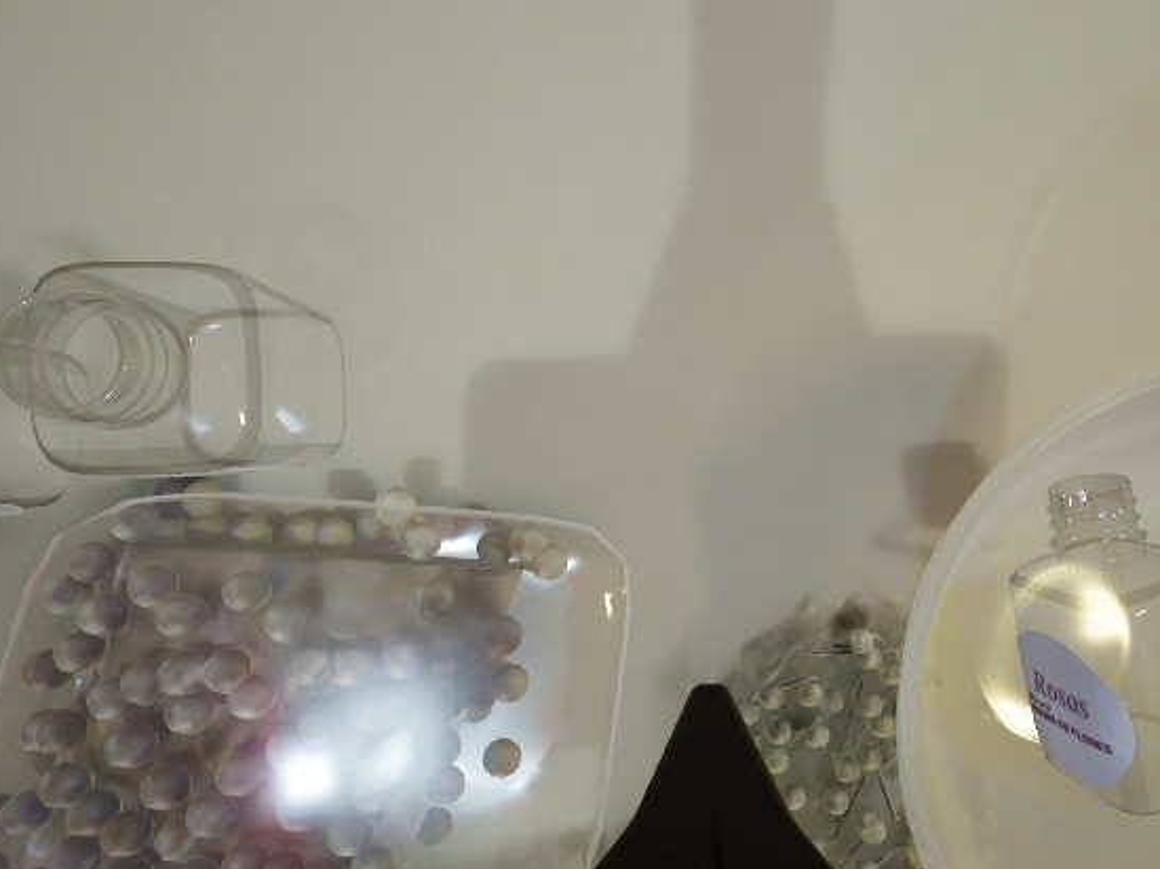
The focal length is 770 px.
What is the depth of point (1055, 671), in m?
0.15
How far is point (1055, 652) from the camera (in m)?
0.14
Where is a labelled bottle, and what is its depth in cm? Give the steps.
Position in the image: (1131, 654)
Opposite edges: (1094, 474), (1148, 814)
Apparent size = sqrt((1148 - 1094)^2 + (814 - 474)^2) = 344 px
Physical size: about 6.2 cm
Distance from the camera = focal length * physical size / apparent size = 770 * 6.2 / 344 = 13.9 cm
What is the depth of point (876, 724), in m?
0.16
